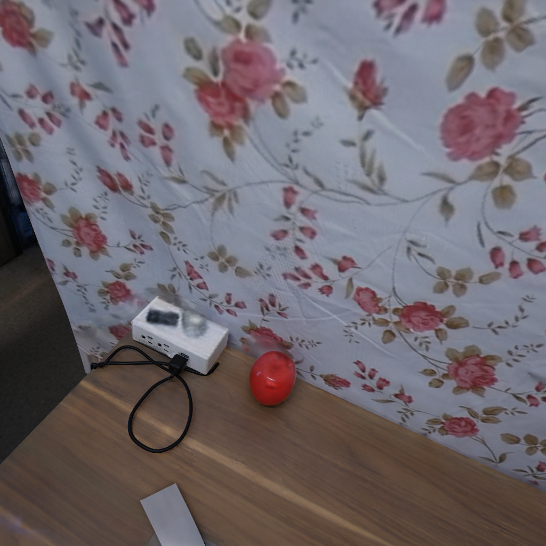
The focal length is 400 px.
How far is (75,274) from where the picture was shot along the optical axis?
70.0 cm

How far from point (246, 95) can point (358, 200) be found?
157 mm

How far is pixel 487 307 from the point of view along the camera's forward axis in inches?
17.79

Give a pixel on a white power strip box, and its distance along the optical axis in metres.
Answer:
[187, 339], 0.619 metres

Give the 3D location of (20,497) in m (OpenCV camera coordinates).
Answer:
(-0.299, 0.266, 0.472)

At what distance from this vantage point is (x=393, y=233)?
0.44 m

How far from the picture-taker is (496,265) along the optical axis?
0.42 m

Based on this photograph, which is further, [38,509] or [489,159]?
[38,509]

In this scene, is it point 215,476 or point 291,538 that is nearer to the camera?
point 291,538

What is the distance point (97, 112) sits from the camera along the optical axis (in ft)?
1.62

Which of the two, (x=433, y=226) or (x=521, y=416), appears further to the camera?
(x=521, y=416)

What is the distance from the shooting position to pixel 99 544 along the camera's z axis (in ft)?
1.49

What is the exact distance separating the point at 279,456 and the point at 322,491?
0.07 meters

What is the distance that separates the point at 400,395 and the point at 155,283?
1.423 ft

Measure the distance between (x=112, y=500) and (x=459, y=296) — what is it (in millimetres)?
482

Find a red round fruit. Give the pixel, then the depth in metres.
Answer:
[266,370], 0.575 metres

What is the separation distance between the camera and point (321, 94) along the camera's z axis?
0.37m

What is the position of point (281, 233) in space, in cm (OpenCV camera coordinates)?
(1.1, -4.9, 49.1)

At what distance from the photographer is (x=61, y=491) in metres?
0.48
